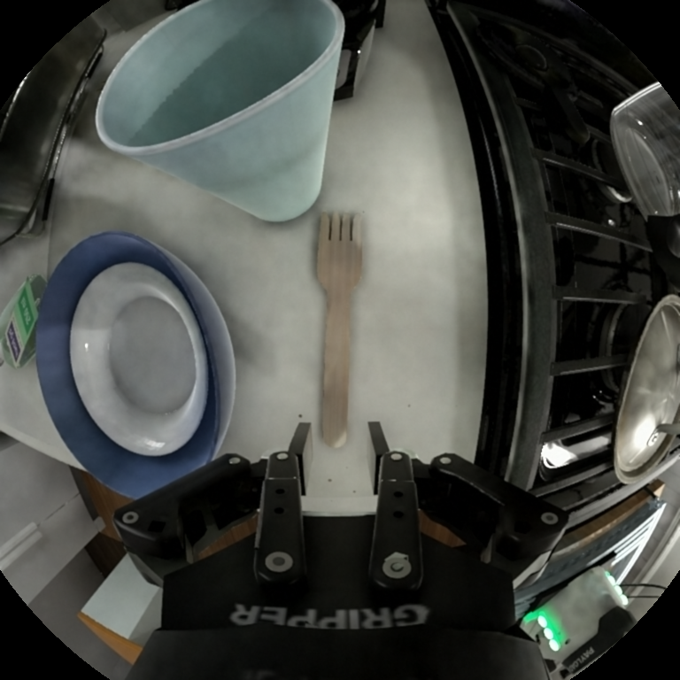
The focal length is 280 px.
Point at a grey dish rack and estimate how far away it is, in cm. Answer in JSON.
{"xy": [46, 210], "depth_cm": 16.9}
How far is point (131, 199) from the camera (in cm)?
17.4
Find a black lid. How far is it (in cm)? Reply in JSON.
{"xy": [571, 125], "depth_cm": 11.4}
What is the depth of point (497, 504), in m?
0.069
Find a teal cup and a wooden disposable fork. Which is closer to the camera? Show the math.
Teal cup: at (173, 100), depth ≈ 8.0 cm
Wooden disposable fork: at (333, 260), depth ≈ 17.7 cm
Comparison: 8.0 < 17.7
Closer to the camera: teal cup
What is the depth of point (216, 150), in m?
0.060
